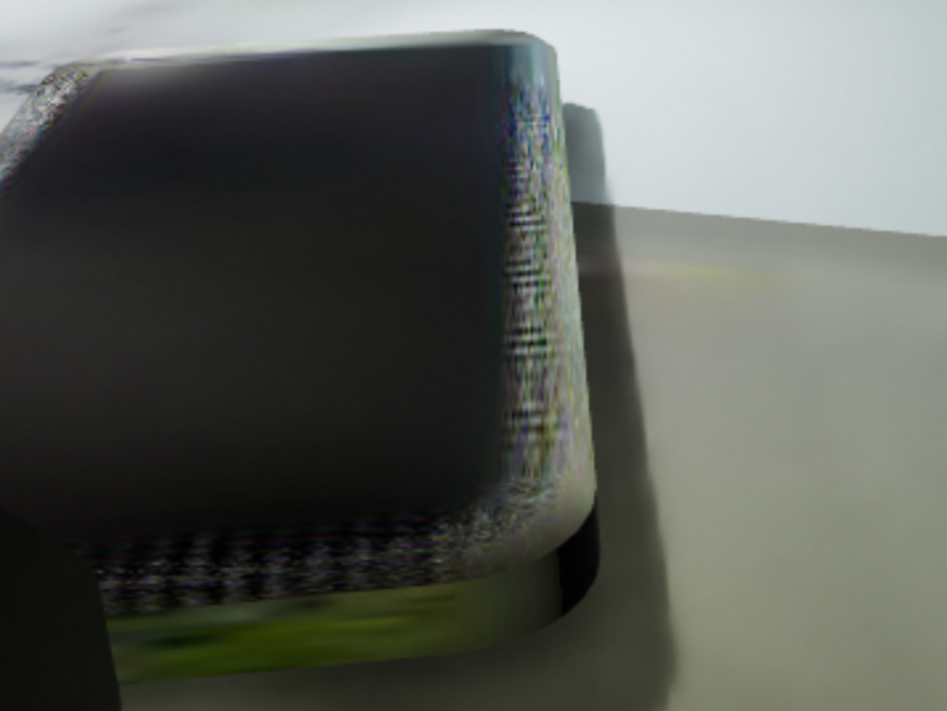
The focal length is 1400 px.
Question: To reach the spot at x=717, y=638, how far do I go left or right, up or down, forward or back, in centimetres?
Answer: 1.0cm to the right, then 2.3cm down, then 3.8cm forward

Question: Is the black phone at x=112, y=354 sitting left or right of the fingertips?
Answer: left

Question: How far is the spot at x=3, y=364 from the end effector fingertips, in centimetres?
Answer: 9.9cm

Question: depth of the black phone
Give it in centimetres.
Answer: 15.7cm

